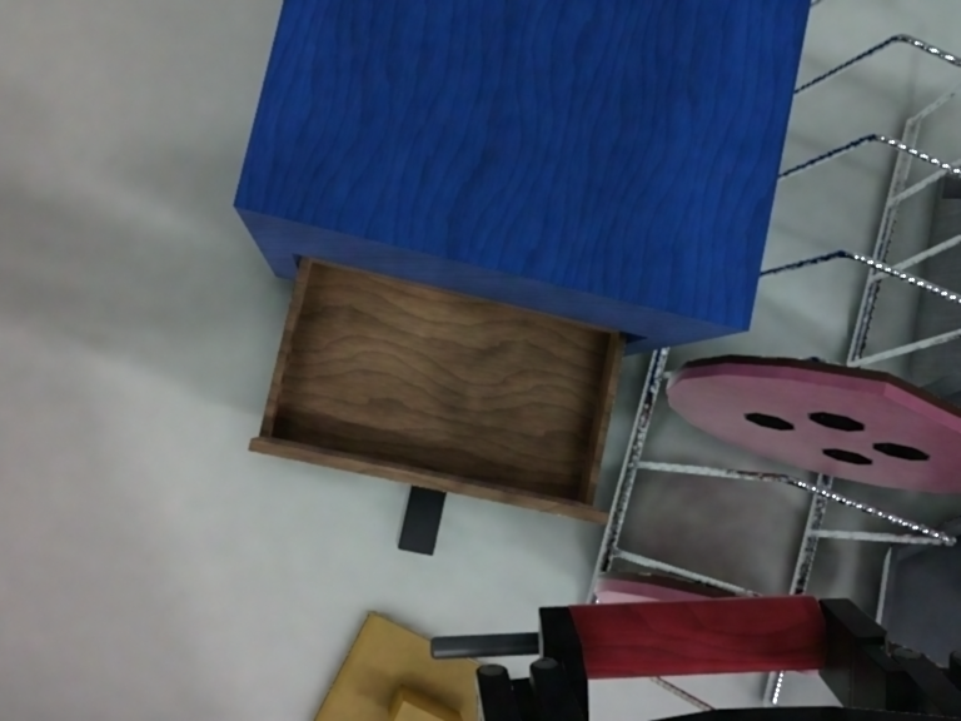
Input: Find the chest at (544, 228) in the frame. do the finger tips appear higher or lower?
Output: Lower.
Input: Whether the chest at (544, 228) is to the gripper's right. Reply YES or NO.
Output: NO.
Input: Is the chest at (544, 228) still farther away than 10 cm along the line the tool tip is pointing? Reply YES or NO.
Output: NO.
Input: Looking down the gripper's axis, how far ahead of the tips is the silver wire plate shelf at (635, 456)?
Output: Roughly 16.0 cm.
